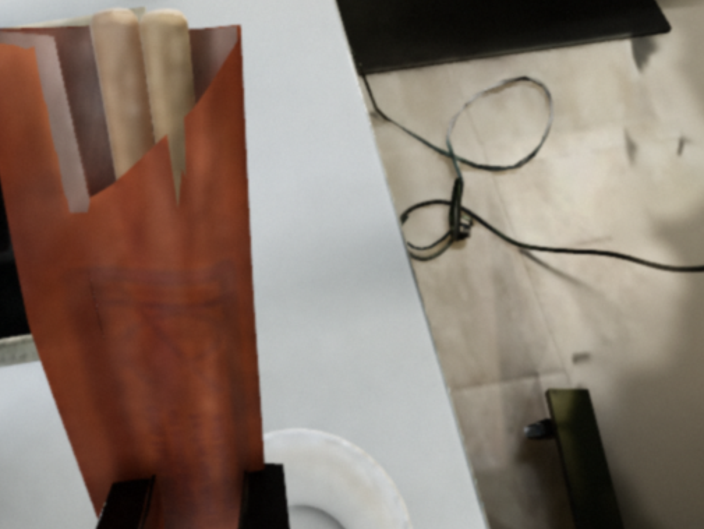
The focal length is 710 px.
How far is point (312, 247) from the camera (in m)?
0.464
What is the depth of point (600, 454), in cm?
114.9
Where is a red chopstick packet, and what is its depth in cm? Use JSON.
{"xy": [176, 402], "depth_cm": 10.3}
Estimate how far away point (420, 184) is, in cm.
150.1
